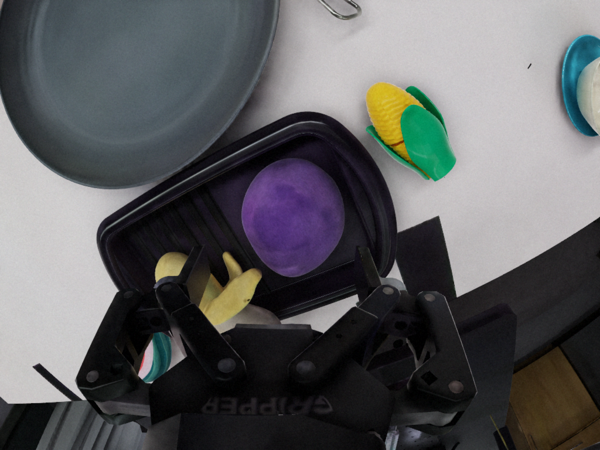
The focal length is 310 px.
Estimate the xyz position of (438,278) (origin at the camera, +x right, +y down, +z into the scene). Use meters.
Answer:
(0.137, 0.053, 0.285)

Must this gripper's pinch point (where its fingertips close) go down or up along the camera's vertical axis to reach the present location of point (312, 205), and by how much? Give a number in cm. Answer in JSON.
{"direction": "up", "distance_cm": 2.7}

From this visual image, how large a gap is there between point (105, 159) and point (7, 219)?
203 millimetres

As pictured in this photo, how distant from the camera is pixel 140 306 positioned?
0.13 metres

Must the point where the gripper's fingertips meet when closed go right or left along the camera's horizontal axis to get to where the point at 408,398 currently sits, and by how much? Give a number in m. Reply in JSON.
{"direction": "right", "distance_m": 0.048}

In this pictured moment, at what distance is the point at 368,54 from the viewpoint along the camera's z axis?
0.20 m

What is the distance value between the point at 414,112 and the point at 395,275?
15.9 cm

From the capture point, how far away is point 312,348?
98 mm

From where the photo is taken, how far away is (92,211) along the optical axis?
0.834ft

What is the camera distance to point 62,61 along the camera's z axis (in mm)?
184

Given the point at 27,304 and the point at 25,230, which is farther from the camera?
the point at 27,304

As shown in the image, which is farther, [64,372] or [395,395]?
[64,372]

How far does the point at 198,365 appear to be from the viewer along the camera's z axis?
3.89 inches

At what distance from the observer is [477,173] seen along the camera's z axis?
0.772ft

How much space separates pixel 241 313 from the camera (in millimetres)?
230

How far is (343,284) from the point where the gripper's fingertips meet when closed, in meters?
0.08

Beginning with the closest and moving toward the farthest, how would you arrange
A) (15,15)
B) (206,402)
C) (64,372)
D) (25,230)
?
1. (206,402)
2. (15,15)
3. (25,230)
4. (64,372)

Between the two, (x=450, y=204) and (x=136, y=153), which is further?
(x=450, y=204)

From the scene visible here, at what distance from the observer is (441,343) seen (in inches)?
4.01

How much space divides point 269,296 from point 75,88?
25.7 cm

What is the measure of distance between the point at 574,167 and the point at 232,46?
0.34m

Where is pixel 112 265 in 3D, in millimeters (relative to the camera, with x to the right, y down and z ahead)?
(-169, 36, 245)

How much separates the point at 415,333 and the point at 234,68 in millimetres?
196

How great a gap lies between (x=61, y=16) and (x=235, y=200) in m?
0.23

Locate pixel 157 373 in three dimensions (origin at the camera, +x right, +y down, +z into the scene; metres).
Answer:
(-0.163, 0.170, 0.302)

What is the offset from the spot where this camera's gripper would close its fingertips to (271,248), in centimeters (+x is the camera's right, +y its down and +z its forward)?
(-0.6, -0.1, 0.1)

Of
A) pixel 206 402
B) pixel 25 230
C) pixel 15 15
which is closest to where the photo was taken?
pixel 206 402
